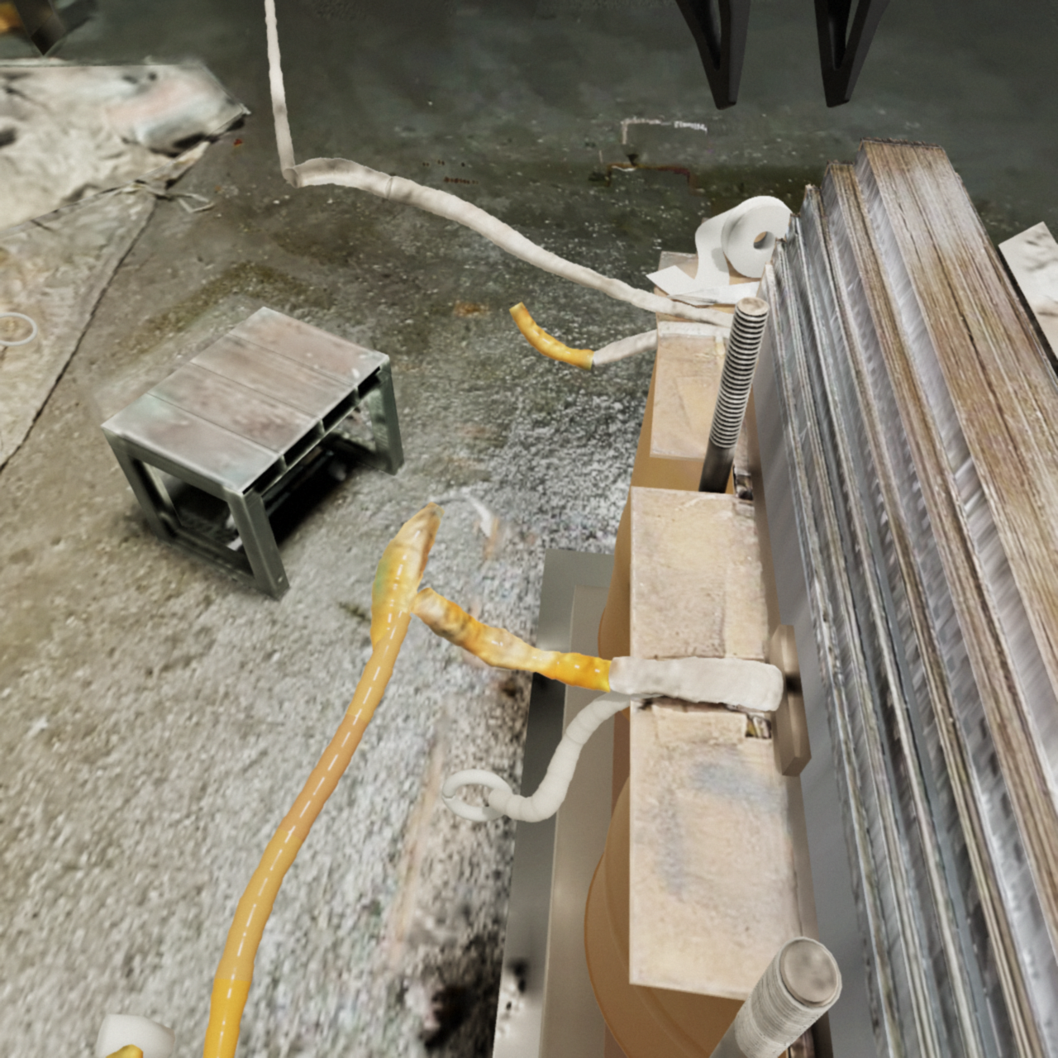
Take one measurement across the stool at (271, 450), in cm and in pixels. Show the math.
Physical size ≈ 31.9 cm
Edges: (156, 535), (390, 365)
Size in the image = sqrt((390 - 156)^2 + (535 - 365)^2) = 289 px
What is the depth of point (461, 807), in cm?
31.6
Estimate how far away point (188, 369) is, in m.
0.857
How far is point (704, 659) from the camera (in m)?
0.265
